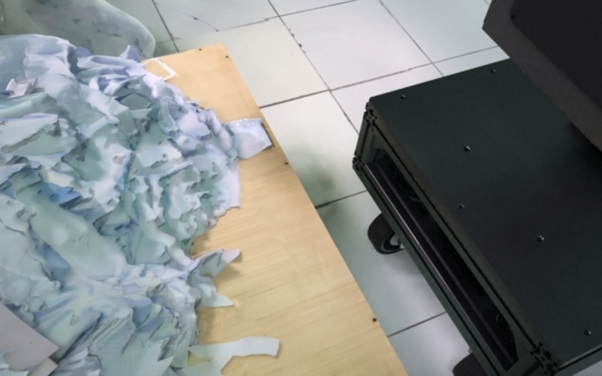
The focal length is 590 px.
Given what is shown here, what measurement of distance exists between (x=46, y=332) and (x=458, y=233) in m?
0.57

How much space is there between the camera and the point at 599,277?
82.8 centimetres

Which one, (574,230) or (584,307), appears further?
(574,230)

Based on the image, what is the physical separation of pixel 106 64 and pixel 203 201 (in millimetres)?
280

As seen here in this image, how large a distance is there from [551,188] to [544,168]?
1.60 inches

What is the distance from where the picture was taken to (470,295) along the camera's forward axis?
94.7cm

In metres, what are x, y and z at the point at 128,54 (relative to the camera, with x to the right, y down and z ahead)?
(-0.307, -0.238, 1.040)

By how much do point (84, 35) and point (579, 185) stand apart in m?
1.06

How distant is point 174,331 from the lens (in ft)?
2.45

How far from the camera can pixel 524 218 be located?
2.888ft

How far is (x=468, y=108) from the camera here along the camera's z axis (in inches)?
40.02

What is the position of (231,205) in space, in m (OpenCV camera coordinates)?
(-0.110, 0.029, 0.934)

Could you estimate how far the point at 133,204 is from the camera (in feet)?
2.69

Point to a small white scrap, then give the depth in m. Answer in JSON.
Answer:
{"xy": [26, 89], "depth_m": 0.793}

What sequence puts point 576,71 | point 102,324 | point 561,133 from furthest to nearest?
point 561,133, point 576,71, point 102,324

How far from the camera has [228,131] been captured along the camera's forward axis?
101.9 centimetres

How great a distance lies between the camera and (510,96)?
3.429 feet

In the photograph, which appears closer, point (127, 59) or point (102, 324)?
point (102, 324)
